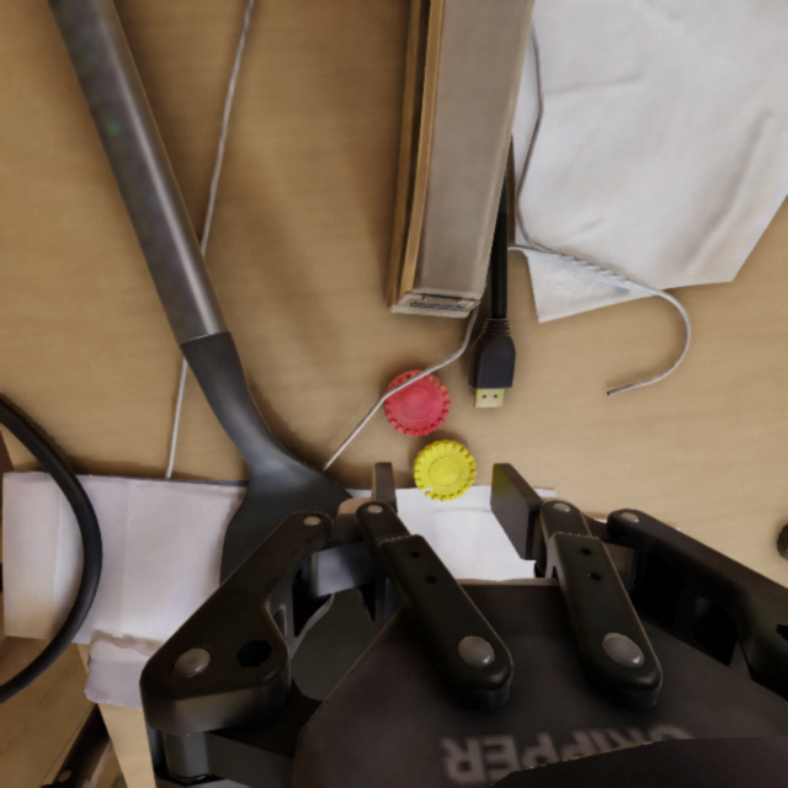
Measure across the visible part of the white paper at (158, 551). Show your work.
Actual size ≈ 8.3 cm
Opposite edges: (155, 646), (161, 479)
Size in the image = √((161 - 155)² + (646 - 479)²) = 167 px
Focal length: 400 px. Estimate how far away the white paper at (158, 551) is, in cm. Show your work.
Distance from the camera = focal length × actual size / size in the image = 400 × 8.3 / 167 = 19.9 cm
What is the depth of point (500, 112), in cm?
12.9
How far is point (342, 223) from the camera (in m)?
0.174
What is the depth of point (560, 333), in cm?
19.4
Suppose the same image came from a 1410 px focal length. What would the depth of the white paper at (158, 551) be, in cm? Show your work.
Distance from the camera = focal length × actual size / size in the image = 1410 × 8.3 / 167 = 70.1 cm
